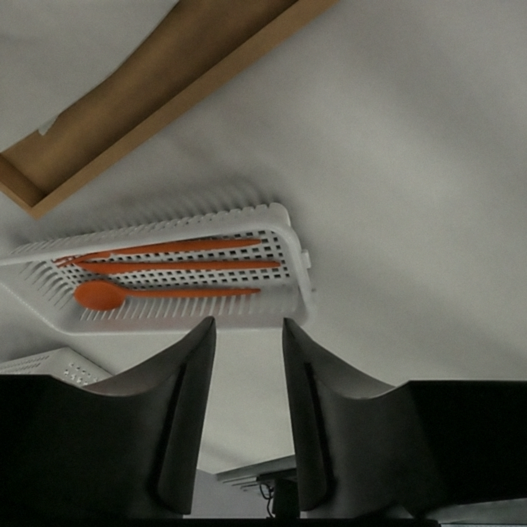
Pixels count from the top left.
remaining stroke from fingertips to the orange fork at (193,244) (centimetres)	9
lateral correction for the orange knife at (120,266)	left
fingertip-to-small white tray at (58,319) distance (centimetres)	26
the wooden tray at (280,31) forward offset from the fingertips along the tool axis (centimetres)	7
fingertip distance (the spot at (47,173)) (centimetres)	18
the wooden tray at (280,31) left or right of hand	right
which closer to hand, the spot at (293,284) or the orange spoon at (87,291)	spot at (293,284)
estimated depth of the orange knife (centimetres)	27
